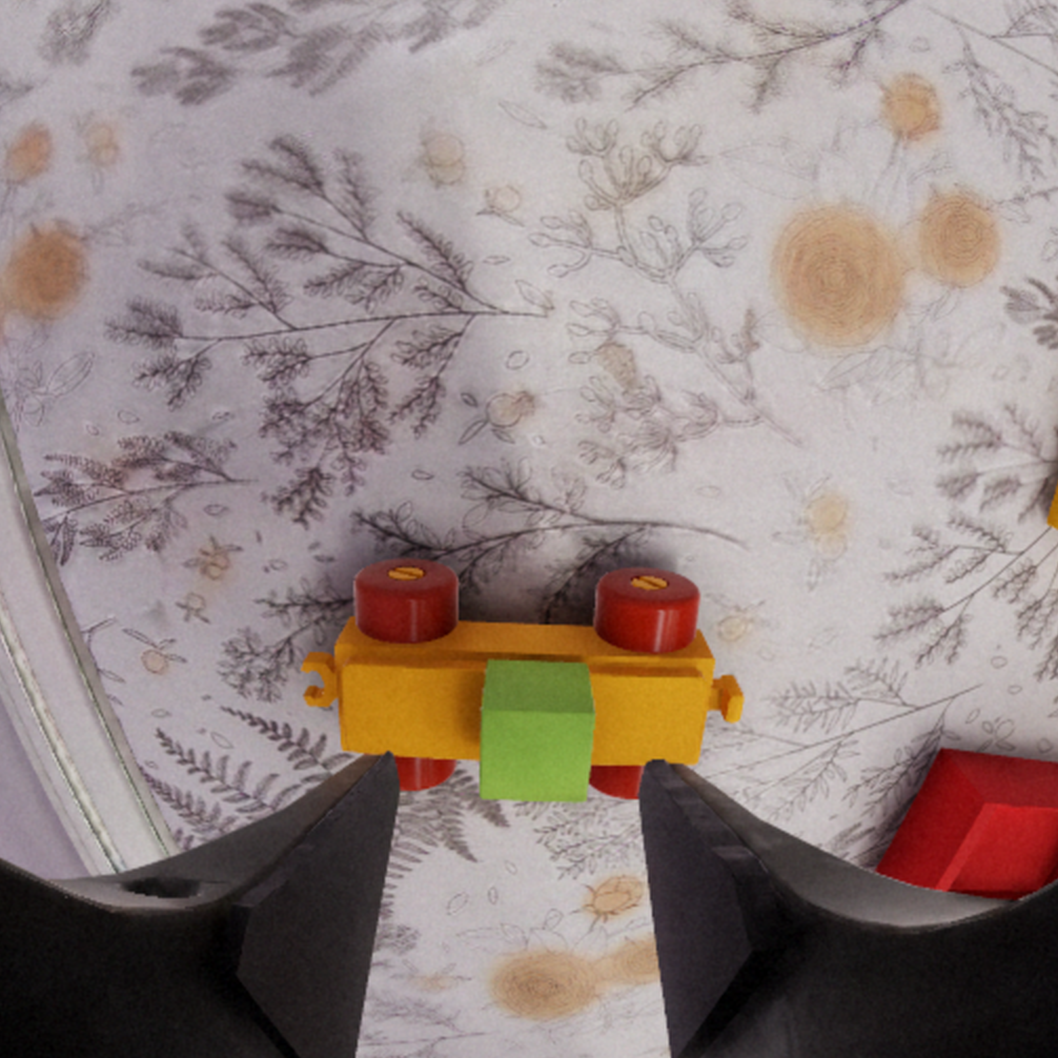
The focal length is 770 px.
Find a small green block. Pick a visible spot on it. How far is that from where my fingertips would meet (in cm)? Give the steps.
Where the fingertips would meet: at (518, 754), depth ≈ 13.8 cm
Small green block: at (545, 756), depth ≈ 16.6 cm
Ahead = object depth - fingertip depth = 16.6 - 13.8 = 2.8 cm
Right of the fingertips ≈ 0.7 cm
Down from the fingertips ≈ 0.9 cm
Total distance = √(ahead² + right² + down²) = √(2.8² + 0.7² + 0.9²) = 3.0 cm
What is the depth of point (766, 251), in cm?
18.2
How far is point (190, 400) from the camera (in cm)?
20.0
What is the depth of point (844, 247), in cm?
18.0
